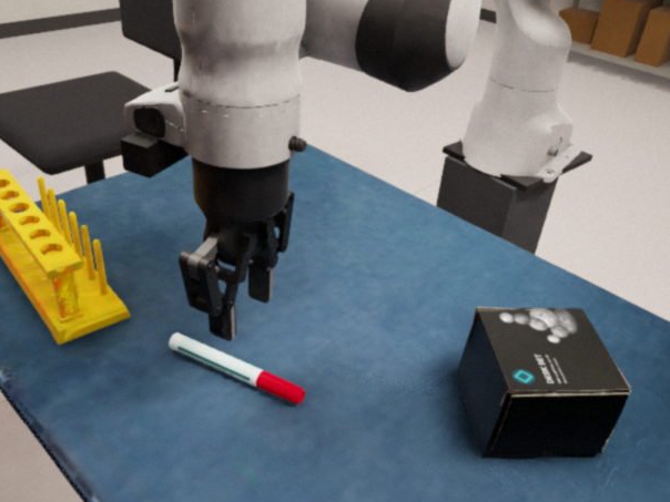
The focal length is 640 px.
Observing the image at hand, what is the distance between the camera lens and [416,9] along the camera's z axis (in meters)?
0.405

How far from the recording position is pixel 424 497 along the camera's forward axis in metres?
0.526

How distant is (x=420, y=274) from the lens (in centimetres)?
78.9

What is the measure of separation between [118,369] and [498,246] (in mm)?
507

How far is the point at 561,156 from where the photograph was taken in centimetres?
108.8

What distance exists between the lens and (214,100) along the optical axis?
16.54 inches

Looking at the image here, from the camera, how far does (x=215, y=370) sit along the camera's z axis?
24.66 inches

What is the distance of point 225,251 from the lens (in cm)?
49.2

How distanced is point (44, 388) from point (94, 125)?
117.2 centimetres

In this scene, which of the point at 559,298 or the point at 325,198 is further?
the point at 325,198

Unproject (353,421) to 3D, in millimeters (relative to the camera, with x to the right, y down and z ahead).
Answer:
(17, 158, 587)

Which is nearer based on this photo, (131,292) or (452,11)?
(452,11)

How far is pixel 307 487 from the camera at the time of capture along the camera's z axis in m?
0.525

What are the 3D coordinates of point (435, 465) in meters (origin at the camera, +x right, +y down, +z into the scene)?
(0.087, 0.187, 0.553)

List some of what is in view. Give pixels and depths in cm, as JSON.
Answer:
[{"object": "white marker", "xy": [230, 361], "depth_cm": 61.4}, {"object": "black box", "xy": [574, 387], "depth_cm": 52.3}, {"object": "yellow test tube rack", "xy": [61, 307], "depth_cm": 63.3}]

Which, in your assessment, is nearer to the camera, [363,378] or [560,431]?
[560,431]

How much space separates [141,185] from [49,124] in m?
0.844

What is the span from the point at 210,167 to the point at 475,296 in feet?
1.354
